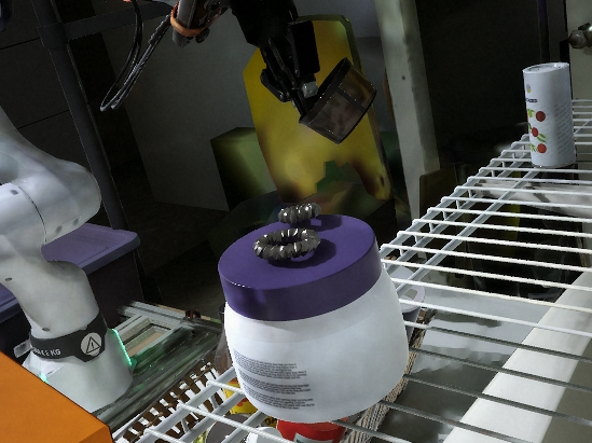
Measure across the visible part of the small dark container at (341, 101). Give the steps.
Physical size ≈ 8.0 cm
Edges: (318, 132), (362, 74)
Apparent size = sqrt((362 - 318)^2 + (132 - 74)^2) = 73 px
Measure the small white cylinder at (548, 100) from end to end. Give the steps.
Physical size ≈ 9.7 cm
Edges: (545, 63), (554, 168)
Apparent size = sqrt((554 - 545)^2 + (168 - 63)^2) = 105 px
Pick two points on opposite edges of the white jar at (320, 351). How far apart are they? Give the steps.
Physical size ≈ 9.8 cm
Edges: (236, 372), (406, 331)
Apparent size = sqrt((406 - 236)^2 + (372 - 331)^2) = 175 px
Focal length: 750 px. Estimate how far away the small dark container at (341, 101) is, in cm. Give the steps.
Distance = focal length * physical size / apparent size = 750 * 8.0 / 73 = 82.2 cm
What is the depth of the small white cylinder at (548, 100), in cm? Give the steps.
Distance = focal length * physical size / apparent size = 750 * 9.7 / 105 = 69.3 cm
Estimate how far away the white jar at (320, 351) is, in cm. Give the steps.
Distance = focal length * physical size / apparent size = 750 * 9.8 / 175 = 42.0 cm
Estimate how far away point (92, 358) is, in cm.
121.2
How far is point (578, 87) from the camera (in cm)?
213.9
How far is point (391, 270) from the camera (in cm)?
61.8
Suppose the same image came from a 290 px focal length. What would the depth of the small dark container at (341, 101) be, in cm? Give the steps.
Distance = focal length * physical size / apparent size = 290 * 8.0 / 73 = 31.8 cm
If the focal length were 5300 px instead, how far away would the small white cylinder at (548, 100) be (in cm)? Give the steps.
Distance = focal length * physical size / apparent size = 5300 * 9.7 / 105 = 489.6 cm
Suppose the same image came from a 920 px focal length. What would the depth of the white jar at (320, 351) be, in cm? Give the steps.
Distance = focal length * physical size / apparent size = 920 * 9.8 / 175 = 51.5 cm
